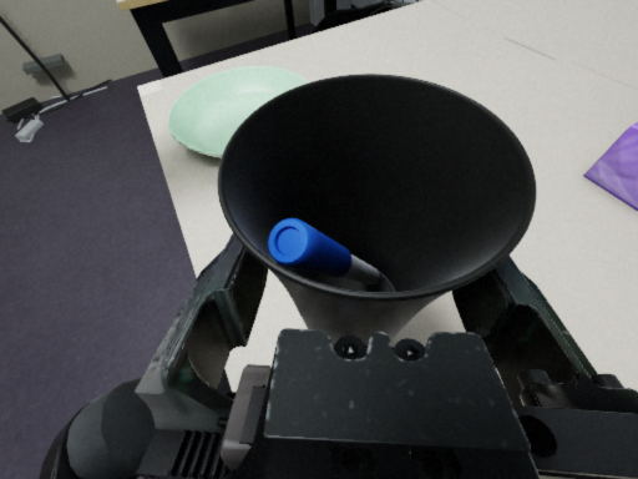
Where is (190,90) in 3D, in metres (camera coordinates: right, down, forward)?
(-0.177, -0.204, 0.391)

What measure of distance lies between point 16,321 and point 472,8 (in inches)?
67.55

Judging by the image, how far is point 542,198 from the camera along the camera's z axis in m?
0.288

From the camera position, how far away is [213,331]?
0.082m

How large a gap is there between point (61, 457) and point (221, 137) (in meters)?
0.372

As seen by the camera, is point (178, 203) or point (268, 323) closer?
point (268, 323)

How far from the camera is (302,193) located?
126mm

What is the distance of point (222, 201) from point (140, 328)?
1.206m

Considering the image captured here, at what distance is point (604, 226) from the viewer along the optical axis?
26.6cm

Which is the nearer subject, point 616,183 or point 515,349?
point 515,349

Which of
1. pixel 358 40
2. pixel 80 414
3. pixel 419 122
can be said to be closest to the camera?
pixel 419 122

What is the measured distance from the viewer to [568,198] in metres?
0.286

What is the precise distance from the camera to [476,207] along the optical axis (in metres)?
0.091

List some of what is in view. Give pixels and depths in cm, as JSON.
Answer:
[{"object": "blue pen", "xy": [328, 260], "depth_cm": 8.3}]

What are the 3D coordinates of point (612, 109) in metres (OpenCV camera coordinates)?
(0.366, -0.162, 0.356)

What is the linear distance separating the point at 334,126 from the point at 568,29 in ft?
2.043

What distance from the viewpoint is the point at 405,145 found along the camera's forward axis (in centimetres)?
11.1

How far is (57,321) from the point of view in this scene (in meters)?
1.079
